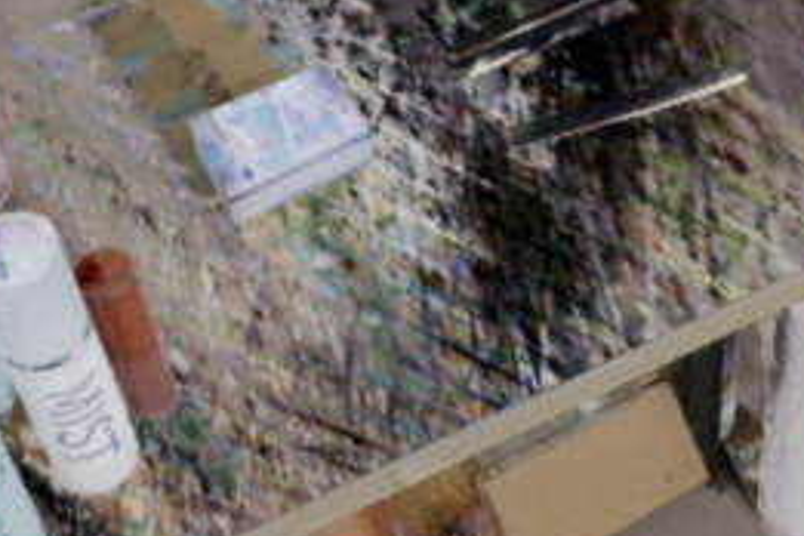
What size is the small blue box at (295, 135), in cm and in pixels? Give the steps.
True span ≈ 6.3 cm
Opposite edges: (209, 172), (353, 111)
Span in the image = √((353 − 209)² + (172 − 111)²) = 156 px
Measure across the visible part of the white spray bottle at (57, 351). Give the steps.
True span ≈ 3.0 cm
Opposite edges: (9, 370), (97, 336)
Span in the image = √((97 − 9)² + (370 − 336)²) = 94 px
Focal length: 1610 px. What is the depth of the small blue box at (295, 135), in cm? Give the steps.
Depth = focal length × true span / span in the image = 1610 × 6.3 / 156 = 65.0 cm
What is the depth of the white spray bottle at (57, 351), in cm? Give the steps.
Depth = focal length × true span / span in the image = 1610 × 3.0 / 94 = 51.4 cm
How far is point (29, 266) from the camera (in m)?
0.486
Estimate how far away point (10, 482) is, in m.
0.518
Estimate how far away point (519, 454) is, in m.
0.819
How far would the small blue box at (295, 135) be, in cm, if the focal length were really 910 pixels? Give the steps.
Depth = focal length × true span / span in the image = 910 × 6.3 / 156 = 36.8 cm
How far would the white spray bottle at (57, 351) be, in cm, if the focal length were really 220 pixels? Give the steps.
Depth = focal length × true span / span in the image = 220 × 3.0 / 94 = 7.0 cm
